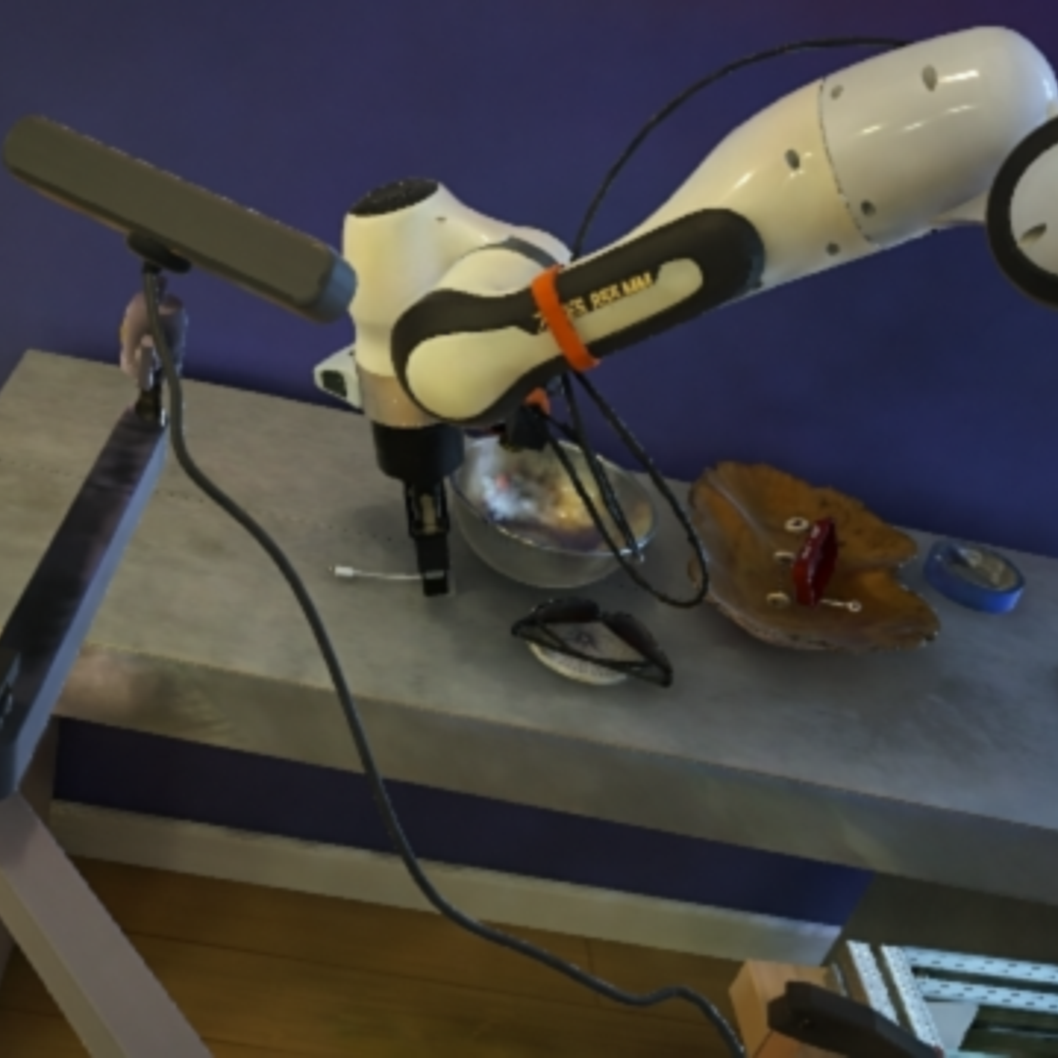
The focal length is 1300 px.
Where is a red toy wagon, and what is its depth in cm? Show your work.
Pixel: (806, 589)
Endpoints: (813, 608), (817, 520)
Span in pixels = √((817 - 813)² + (608 - 520)²) = 88 px
Physical span ≈ 8.8 cm
Distance = focal length · physical span / span in pixels = 1300 · 8.8 / 88 = 130.0 cm
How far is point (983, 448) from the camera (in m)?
1.386
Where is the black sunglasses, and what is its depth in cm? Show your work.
Pixel: (574, 606)
Endpoints: (532, 612), (666, 657)
Span in pixels = √((666 - 532)² + (657 - 612)²) = 141 px
Physical span ≈ 11.8 cm
Distance = focal length · physical span / span in pixels = 1300 · 11.8 / 141 = 108.8 cm
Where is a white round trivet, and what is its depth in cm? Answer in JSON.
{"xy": [598, 639], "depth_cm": 112.2}
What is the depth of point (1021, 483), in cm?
140.9
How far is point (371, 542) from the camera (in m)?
1.190
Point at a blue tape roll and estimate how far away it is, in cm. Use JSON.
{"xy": [936, 574], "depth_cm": 132.0}
